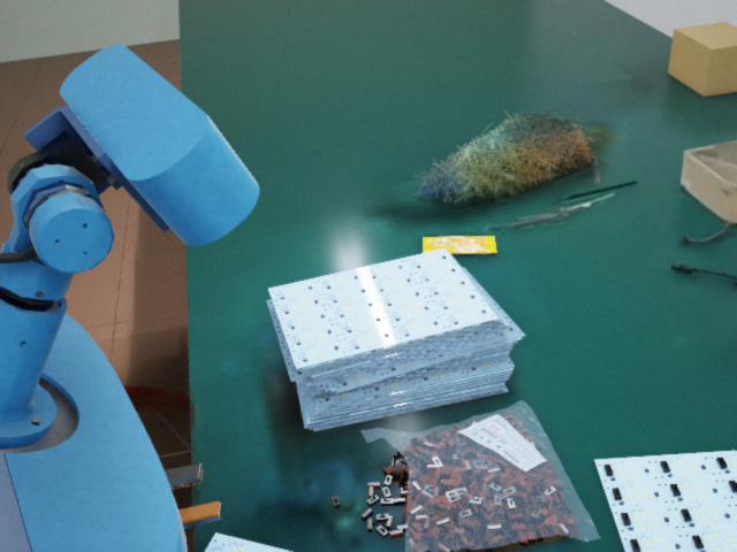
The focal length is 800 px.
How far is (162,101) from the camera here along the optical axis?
35.5cm

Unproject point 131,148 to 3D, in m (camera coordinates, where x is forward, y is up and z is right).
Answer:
(0.339, 0.054, -0.101)

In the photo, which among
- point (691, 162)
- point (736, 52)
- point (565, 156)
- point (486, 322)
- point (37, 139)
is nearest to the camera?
point (37, 139)

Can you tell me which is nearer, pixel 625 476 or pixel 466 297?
pixel 625 476

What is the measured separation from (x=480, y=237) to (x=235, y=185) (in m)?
0.938

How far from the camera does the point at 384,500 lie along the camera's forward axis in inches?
32.72

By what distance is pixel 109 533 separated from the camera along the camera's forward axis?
13.87 inches

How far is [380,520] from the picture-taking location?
812 millimetres

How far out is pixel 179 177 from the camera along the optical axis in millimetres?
318

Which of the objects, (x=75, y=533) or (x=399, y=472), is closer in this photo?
(x=75, y=533)

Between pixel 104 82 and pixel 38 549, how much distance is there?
0.725ft

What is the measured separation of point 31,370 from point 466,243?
2.966 ft

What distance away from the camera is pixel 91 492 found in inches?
14.65

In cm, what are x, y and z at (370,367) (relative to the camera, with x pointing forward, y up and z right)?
(91.4, -10.5, 0.2)

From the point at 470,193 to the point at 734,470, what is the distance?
646 mm

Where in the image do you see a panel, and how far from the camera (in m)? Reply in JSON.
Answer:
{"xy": [324, 304], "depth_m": 0.967}

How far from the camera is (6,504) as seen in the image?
339 mm

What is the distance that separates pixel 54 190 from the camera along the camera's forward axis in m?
0.358
